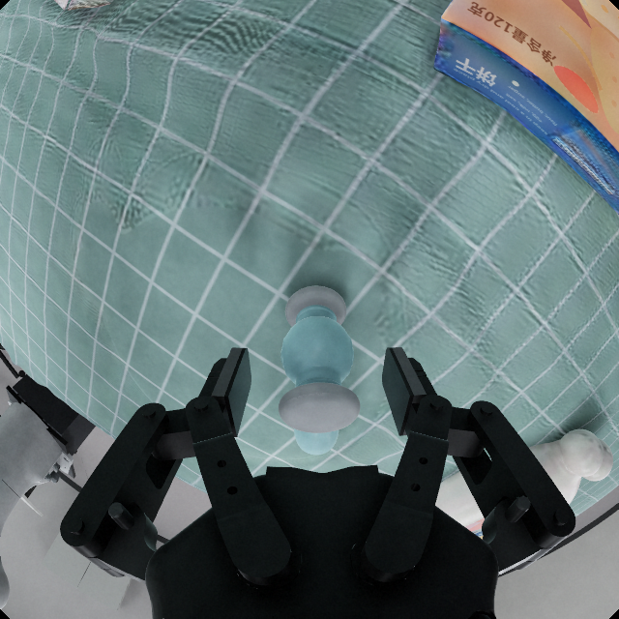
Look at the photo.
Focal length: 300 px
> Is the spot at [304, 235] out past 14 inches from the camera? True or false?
false
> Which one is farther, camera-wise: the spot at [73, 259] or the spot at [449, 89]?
spot at [73, 259]
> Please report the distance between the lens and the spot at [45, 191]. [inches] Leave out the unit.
6.4
